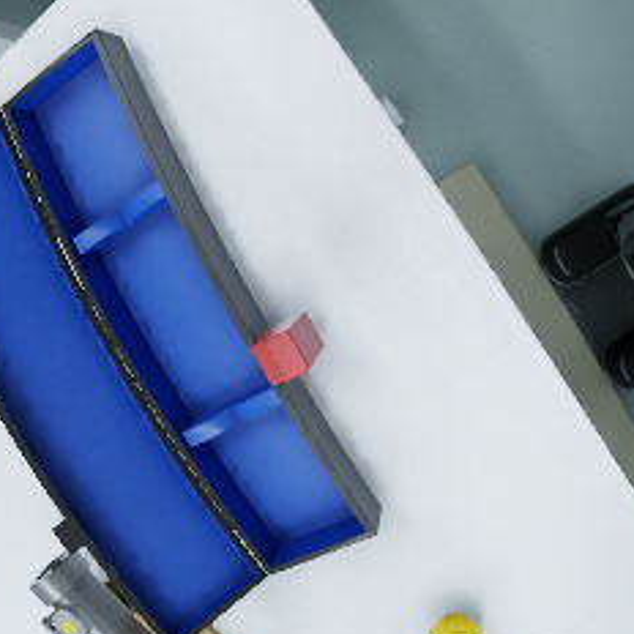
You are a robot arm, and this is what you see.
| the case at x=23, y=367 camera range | 25.4cm |
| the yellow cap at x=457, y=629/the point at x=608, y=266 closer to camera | The yellow cap at x=457, y=629 |
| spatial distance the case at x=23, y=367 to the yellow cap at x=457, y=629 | 24.1cm |
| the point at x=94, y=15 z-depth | 25.7cm |
